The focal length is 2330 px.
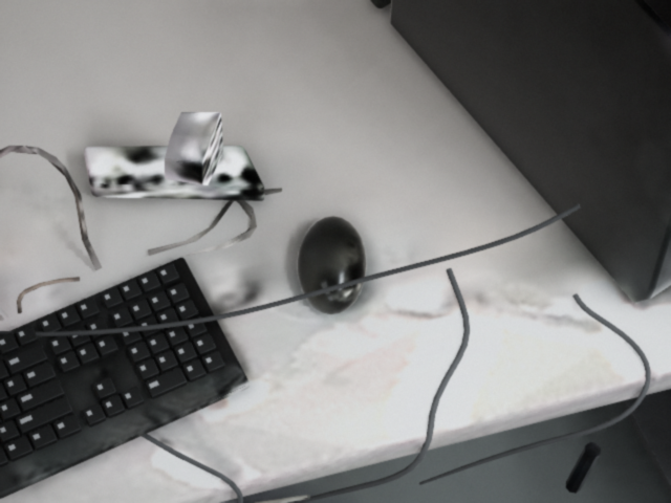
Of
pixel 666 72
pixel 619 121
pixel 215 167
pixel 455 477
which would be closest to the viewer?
pixel 666 72

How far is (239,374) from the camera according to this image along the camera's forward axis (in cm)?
212.6

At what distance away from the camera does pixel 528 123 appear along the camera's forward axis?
7.074 ft

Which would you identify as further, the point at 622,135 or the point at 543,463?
the point at 543,463

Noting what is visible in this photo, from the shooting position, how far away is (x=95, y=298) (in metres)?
2.15

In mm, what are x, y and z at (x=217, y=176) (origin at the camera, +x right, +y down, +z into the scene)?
(-111, -71, 2201)

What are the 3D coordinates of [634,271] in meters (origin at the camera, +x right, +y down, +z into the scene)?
(0.274, 0.019, 2.134)

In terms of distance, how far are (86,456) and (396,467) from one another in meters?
0.83

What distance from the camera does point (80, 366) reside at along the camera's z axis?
2.12 metres

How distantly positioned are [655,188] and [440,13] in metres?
0.31

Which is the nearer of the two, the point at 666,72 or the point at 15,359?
the point at 666,72

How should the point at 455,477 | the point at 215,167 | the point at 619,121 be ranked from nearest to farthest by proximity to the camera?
the point at 619,121 < the point at 215,167 < the point at 455,477

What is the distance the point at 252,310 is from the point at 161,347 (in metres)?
0.09

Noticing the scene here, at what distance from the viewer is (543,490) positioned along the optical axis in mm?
2848

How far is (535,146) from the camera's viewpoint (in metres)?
2.17

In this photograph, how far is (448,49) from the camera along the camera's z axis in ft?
7.30

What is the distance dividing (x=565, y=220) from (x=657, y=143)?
0.878 feet

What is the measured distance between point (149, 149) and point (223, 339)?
206 mm

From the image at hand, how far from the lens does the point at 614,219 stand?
83.04 inches

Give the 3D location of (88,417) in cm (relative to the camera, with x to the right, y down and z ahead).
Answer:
(-22.2, 14.9, 209.5)

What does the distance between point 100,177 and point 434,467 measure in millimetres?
817

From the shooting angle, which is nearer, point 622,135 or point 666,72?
point 666,72

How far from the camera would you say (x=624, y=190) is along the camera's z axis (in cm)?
205.8
